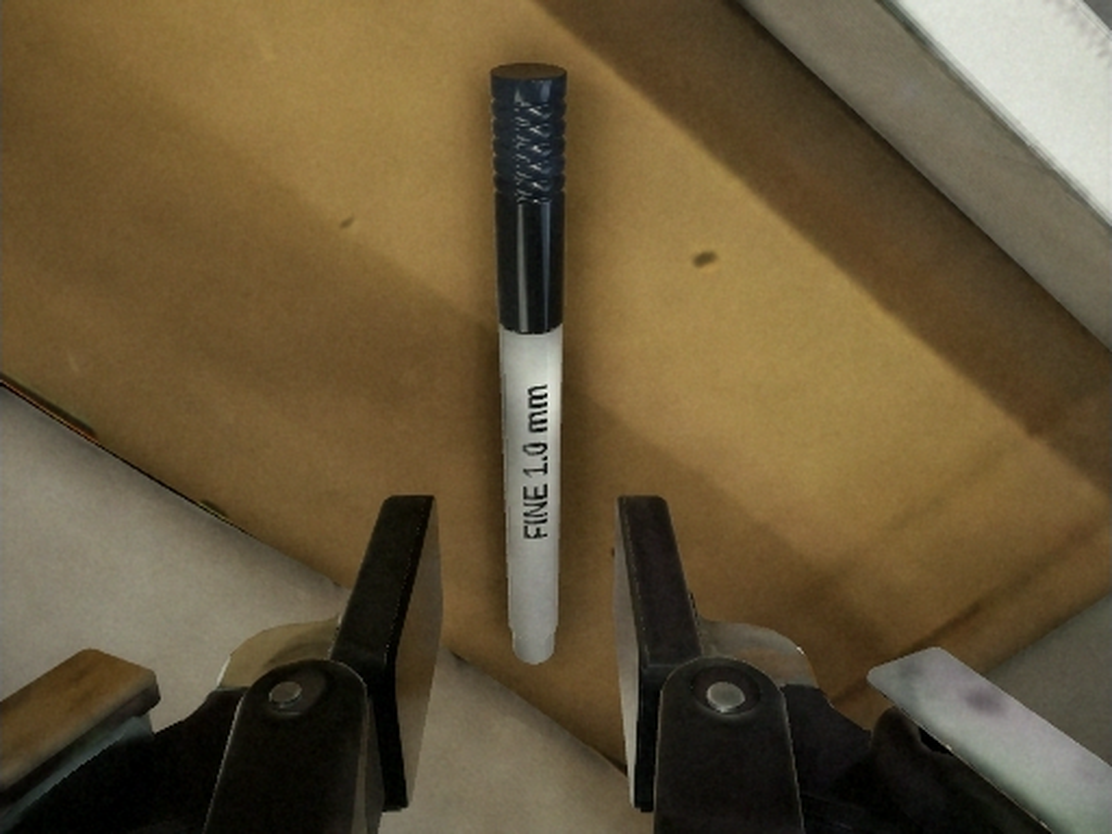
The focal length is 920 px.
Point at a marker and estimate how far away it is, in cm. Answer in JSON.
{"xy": [524, 546], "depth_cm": 19.4}
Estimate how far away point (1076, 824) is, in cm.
6.7
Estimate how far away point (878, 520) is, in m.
0.19
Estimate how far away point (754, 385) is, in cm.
18.3
